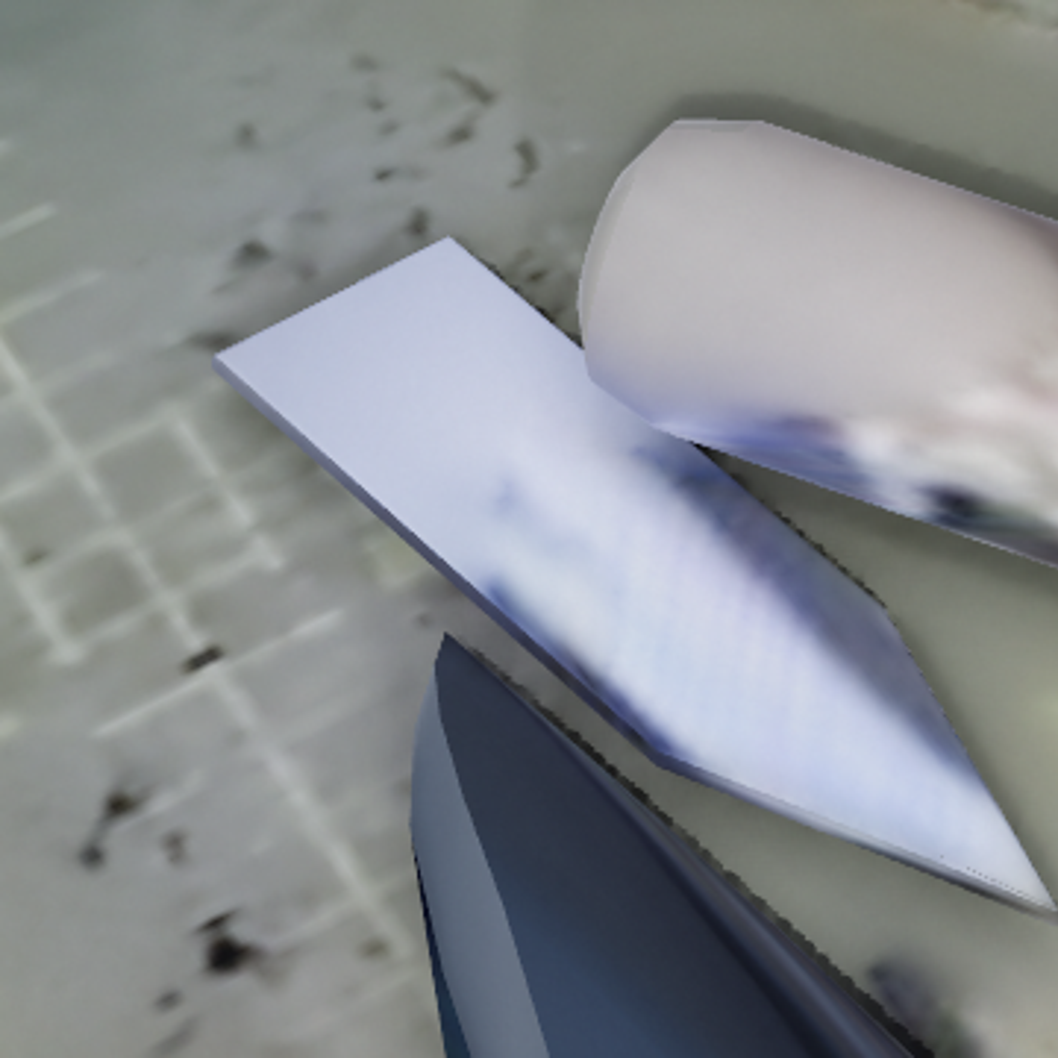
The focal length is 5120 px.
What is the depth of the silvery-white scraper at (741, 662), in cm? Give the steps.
Actual span ≈ 10.7 cm
Opposite edges: (320, 301), (1044, 922)
Span in the image = √((1044 - 320)² + (922 - 301)²) = 954 px
Distance = focal length · actual span / span in the image = 5120 · 10.7 / 954 = 57.4 cm
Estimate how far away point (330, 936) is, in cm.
52.5
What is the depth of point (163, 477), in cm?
55.4
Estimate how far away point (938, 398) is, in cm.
53.0
